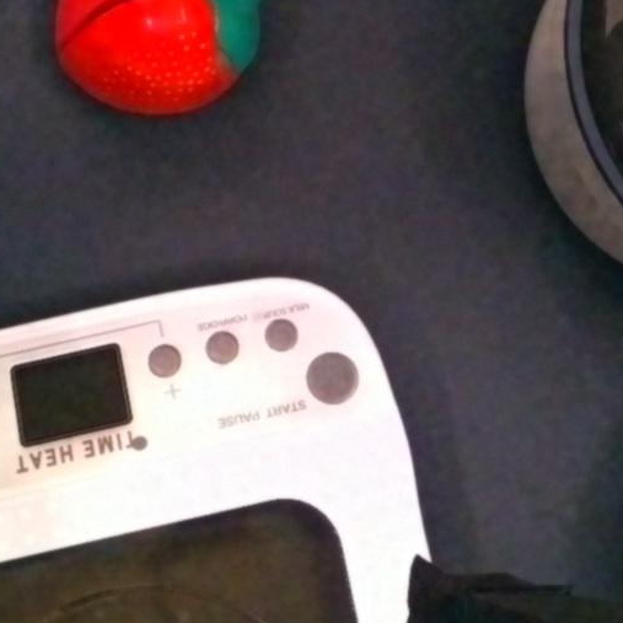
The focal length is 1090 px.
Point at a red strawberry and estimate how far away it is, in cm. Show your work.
Pixel: (202, 48)
Edge pixels: (69, 75), (260, 28)
Size in the image = sqrt((260 - 69)^2 + (75 - 28)^2) = 197 px
Real size ≈ 5.0 cm
Depth = focal length * real size / size in the image = 1090 * 5.0 / 197 = 27.7 cm
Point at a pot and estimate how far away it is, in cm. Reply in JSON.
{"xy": [579, 180], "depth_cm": 26.4}
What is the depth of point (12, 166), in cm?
29.3
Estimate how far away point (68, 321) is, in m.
0.269
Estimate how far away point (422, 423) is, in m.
0.295
